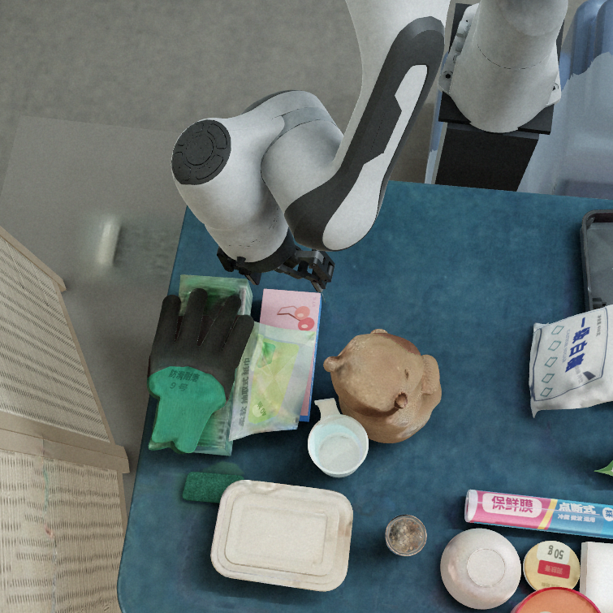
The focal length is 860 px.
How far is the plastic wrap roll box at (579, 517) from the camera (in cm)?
114.7
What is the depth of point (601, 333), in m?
1.099
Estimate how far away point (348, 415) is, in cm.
116.5
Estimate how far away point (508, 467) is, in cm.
120.9
